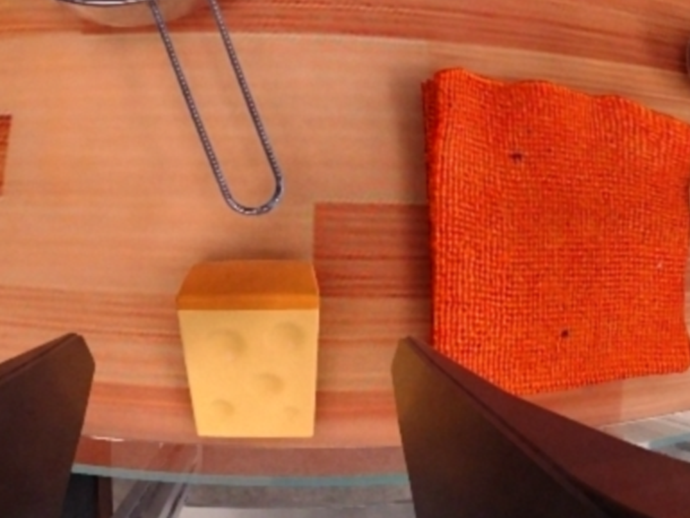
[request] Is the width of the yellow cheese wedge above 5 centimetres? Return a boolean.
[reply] False
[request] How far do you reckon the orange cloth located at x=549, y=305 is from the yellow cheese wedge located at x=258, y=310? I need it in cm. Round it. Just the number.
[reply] 10
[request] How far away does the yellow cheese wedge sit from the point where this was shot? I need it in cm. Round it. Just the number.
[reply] 15
